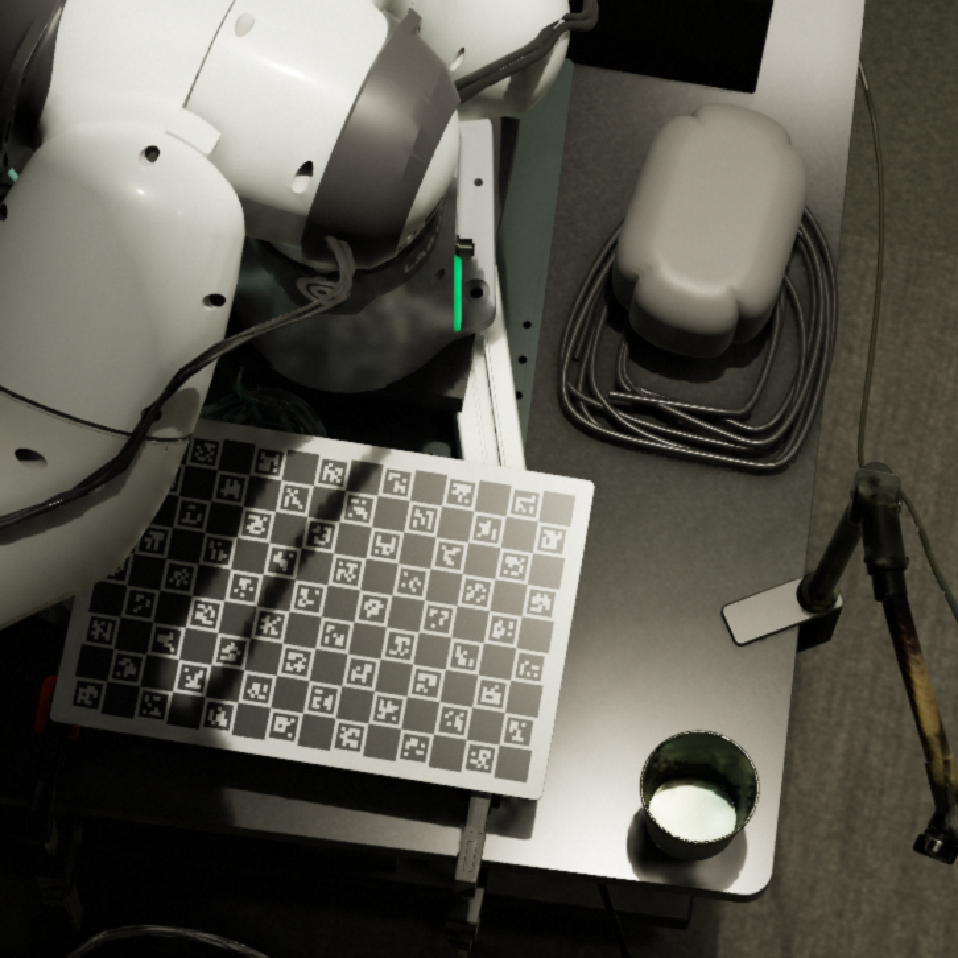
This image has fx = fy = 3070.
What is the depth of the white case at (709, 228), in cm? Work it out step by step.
Real size ≈ 16.5 cm
Opposite edges: (669, 350), (750, 109)
Apparent size = sqrt((750 - 669)^2 + (350 - 109)^2) = 254 px
Distance from the camera = focal length * real size / apparent size = 3070 * 16.5 / 254 = 199.4 cm
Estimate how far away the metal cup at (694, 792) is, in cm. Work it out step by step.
Real size ≈ 8.2 cm
Opposite edges: (650, 837), (741, 746)
Apparent size = sqrt((741 - 650)^2 + (837 - 746)^2) = 129 px
Distance from the camera = focal length * real size / apparent size = 3070 * 8.2 / 129 = 195.1 cm
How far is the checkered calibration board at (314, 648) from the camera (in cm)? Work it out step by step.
Real size ≈ 20.0 cm
Opposite edges: (296, 761), (348, 442)
Apparent size = sqrt((348 - 296)^2 + (761 - 442)^2) = 323 px
Distance from the camera = focal length * real size / apparent size = 3070 * 20.0 / 323 = 190.1 cm
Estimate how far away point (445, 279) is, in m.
1.868
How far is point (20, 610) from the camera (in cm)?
123.0
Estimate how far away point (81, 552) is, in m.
1.236
